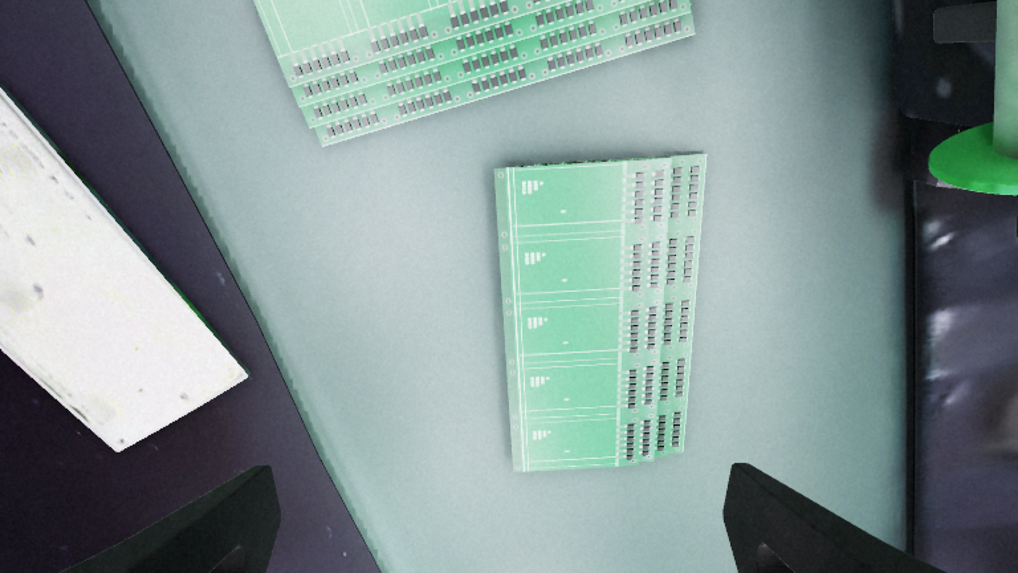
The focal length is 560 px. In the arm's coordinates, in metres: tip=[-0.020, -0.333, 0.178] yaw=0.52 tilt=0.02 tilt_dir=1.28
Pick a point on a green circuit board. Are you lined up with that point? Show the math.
Green circuit board: at (680, 403)
Where the gripper would land: (499, 219)
Error right in the picture ≈ 0.114 m
Error up in the picture ≈ -0.123 m
Picture right, in the arm's axes = (cos(yaw), sin(yaw)) = (cos(0.52), sin(0.52)) = (0.868, 0.497)
Picture up, in the arm's axes = (-sin(yaw), cos(yaw)) = (-0.497, 0.868)
Move = error right × picture right + error up × picture up = 0.114 × (0.868, 0.497) + (-0.123) × (-0.497, 0.868) = (0.160, -0.050) m
Goal = tip + move = (-0.020, -0.333) + (0.160, -0.050) = (0.140, -0.383) m
Length of the move = √(0.160² + (-0.050)²) = 0.168 m
Lined up (within 0.02 m)? 0.168 ≥ 0.02, so no
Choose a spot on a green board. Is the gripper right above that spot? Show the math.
Green board: at (623, 45)
Where the gripper would land: (499, 219)
Error right in the picture ≈ 0.061 m
Error up in the picture ≈ 0.085 m
Picture right, in the arm's axes = (cos(yaw), sin(yaw)) = (cos(0.52), sin(0.52)) = (0.868, 0.497)
Picture up, in the arm's axes = (-sin(yaw), cos(yaw)) = (-0.497, 0.868)
Move = error right × picture right + error up × picture up = 0.061 × (0.868, 0.497) + 0.085 × (-0.497, 0.868) = (0.011, 0.104) m
Goal = tip + move = (-0.020, -0.333) + (0.011, 0.104) = (-0.009, -0.229) m
Length of the move = √(0.011² + 0.104²) = 0.105 m
Lined up (within 0.02 m)? 0.105 ≥ 0.02, so no
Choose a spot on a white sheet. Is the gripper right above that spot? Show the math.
White sheet: at (78, 322)
Where the gripper would land: (499, 219)
Error right in the picture ≈ -0.237 m
Error up in the picture ≈ -0.059 m
Picture right, in the arm's axes = (cos(yaw), sin(yaw)) = (cos(0.52), sin(0.52)) = (0.868, 0.497)
Picture up, in the arm's axes = (-sin(yaw), cos(yaw)) = (-0.497, 0.868)
Move = error right × picture right + error up × picture up = -0.237 × (0.868, 0.497) + (-0.059) × (-0.497, 0.868) = (-0.176, -0.169) m
Goal = tip + move = (-0.020, -0.333) + (-0.176, -0.169) = (-0.196, -0.502) m
Length of the move = √((-0.176)² + (-0.169)²) = 0.244 m
Lined up (within 0.02 m)? 0.244 ≥ 0.02, so no
